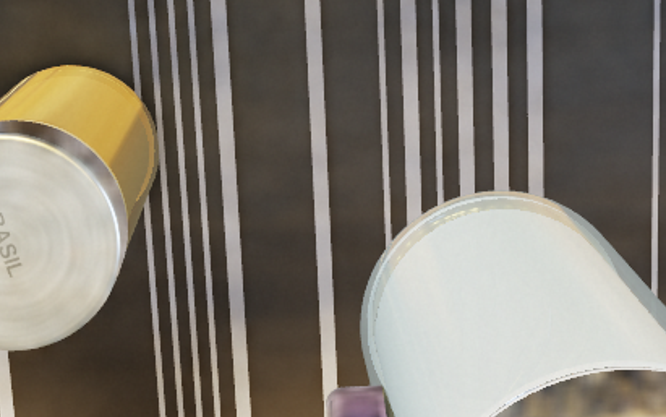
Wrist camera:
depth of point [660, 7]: 14 inches.
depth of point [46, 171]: 10 inches.
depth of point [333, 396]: 6 inches.
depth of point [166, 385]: 15 inches.
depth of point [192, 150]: 14 inches.
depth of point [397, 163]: 14 inches.
